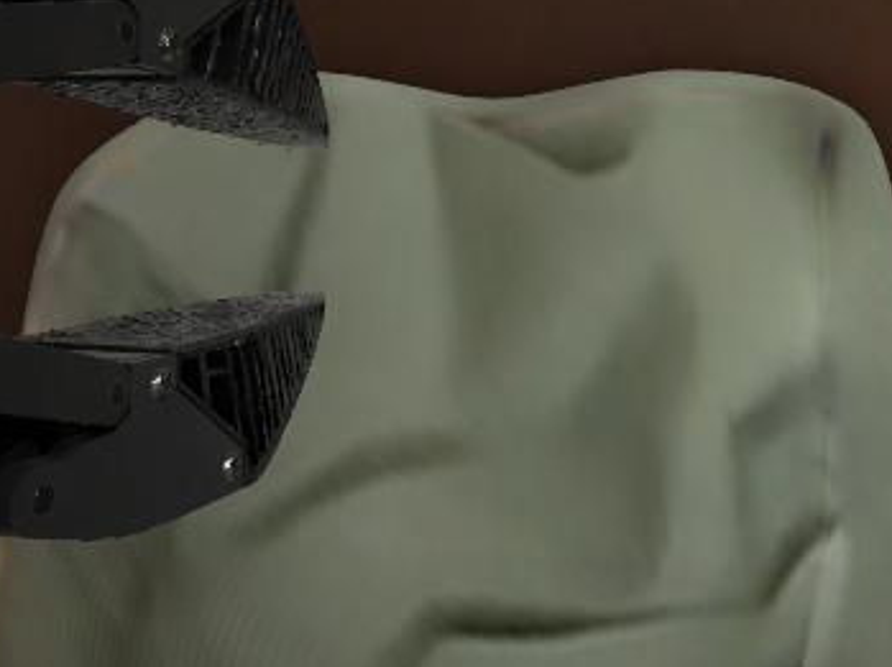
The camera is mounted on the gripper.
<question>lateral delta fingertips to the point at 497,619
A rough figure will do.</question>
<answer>right by 0.03 metres</answer>
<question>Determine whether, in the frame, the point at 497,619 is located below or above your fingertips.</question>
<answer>below</answer>
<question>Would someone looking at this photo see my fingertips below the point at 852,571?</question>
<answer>no</answer>
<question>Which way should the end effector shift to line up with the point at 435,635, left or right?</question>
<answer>right</answer>
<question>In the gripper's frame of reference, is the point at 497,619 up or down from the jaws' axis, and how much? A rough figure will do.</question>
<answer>down by 0.10 metres</answer>
